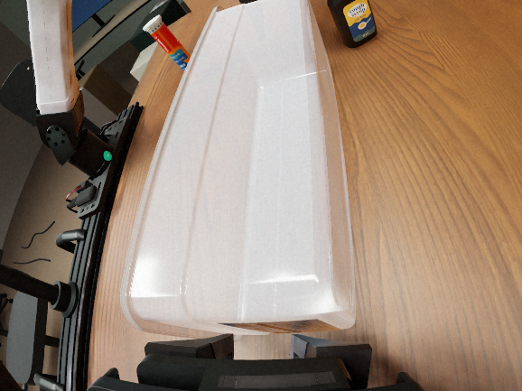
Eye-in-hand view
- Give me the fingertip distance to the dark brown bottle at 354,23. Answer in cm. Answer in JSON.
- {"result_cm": 34.5}
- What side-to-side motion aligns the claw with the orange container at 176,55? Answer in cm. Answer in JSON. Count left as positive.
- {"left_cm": 14.6}
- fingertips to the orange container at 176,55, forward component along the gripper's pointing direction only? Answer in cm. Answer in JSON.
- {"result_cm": 25.2}
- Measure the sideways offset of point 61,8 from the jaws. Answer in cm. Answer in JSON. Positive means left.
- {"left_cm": 24.0}
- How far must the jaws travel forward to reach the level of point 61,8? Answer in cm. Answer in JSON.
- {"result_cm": 6.3}
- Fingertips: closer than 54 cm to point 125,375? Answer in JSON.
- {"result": true}
